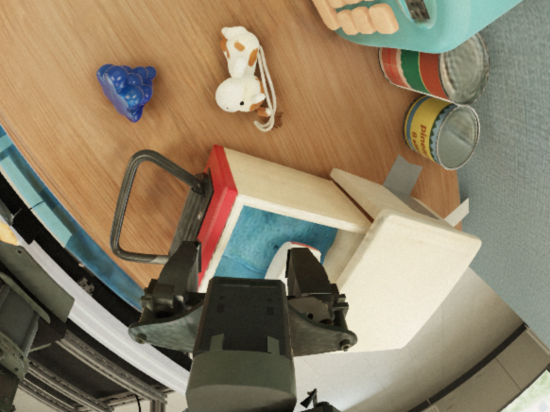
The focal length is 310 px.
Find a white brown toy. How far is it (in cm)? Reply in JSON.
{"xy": [242, 56], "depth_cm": 21.2}
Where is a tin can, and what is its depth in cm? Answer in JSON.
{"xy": [444, 125], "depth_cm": 22.7}
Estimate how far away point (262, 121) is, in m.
0.256
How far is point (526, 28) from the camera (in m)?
0.141
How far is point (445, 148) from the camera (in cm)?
23.6
